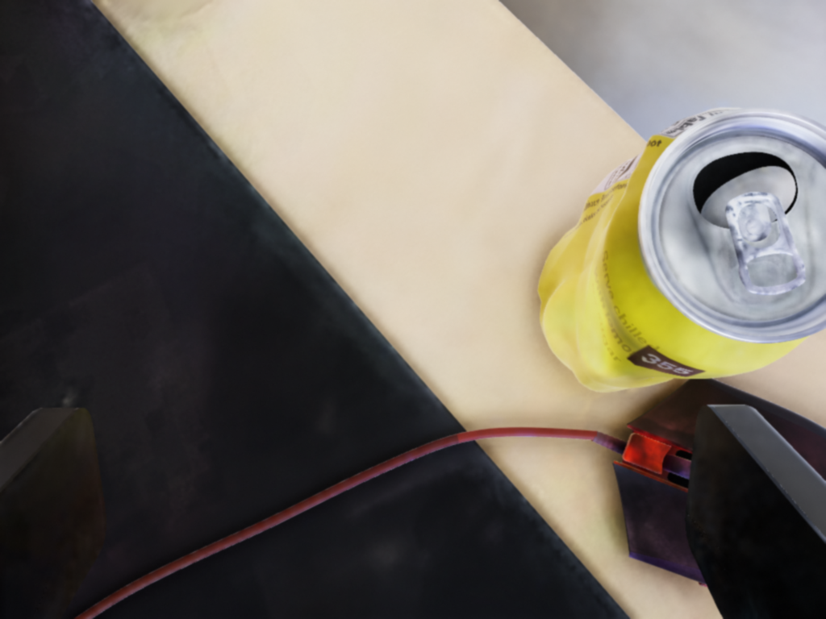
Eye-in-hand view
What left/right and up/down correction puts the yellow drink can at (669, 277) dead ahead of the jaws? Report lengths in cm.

6.1 cm right, 0.7 cm up

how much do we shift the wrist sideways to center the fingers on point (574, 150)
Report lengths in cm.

6.5 cm right

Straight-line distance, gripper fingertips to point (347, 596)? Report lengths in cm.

17.5 cm

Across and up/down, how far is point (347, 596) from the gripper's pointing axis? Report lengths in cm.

2.1 cm left, 12.6 cm down

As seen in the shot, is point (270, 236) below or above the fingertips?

Above

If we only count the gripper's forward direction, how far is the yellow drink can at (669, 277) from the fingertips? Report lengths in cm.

6.3 cm

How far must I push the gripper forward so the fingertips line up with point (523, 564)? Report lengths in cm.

12.5 cm

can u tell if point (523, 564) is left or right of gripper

Right

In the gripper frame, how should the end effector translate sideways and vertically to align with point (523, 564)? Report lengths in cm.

4.1 cm right, 11.7 cm down

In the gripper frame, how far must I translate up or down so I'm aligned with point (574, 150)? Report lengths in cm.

2.1 cm up

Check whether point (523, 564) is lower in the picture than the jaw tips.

Yes

